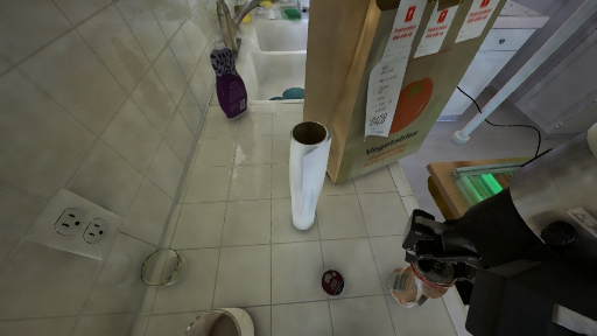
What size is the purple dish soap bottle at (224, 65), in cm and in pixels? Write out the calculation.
Real span: about 23.6 cm
Edges: (217, 35), (237, 117)
Apparent span = sqrt((237 - 217)^2 + (117 - 35)^2) = 84 px
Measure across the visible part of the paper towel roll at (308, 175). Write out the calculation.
Real span: about 5.5 cm
Edges: (289, 174), (325, 176)
Apparent span = sqrt((325 - 289)^2 + (176 - 174)^2) = 36 px
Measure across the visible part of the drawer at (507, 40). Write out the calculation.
Real span: about 17.1 cm
Edges: (507, 28), (507, 50)
Apparent span = 50 - 28 = 22 px
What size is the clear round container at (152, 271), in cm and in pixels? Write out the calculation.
Real span: about 7.2 cm
Edges: (149, 255), (176, 282)
Apparent span = sqrt((176 - 149)^2 + (282 - 255)^2) = 38 px
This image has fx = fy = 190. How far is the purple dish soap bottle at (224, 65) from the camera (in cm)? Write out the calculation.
Distance = focal length * real span / apparent span = 190 * 23.6 / 84 = 53.4 cm
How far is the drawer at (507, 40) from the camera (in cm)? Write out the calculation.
Distance = focal length * real span / apparent span = 190 * 17.1 / 22 = 147.7 cm
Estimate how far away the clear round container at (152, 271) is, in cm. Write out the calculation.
Distance = focal length * real span / apparent span = 190 * 7.2 / 38 = 36.0 cm
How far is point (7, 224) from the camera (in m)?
0.198
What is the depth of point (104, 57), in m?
0.313
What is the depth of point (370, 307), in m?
0.365
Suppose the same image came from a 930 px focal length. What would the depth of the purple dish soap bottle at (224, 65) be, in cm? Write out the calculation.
Distance = focal length * real span / apparent span = 930 * 23.6 / 84 = 261.3 cm
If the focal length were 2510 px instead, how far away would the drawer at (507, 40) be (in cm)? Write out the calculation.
Distance = focal length * real span / apparent span = 2510 * 17.1 / 22 = 1951.0 cm
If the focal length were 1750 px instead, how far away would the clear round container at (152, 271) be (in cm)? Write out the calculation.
Distance = focal length * real span / apparent span = 1750 * 7.2 / 38 = 331.6 cm
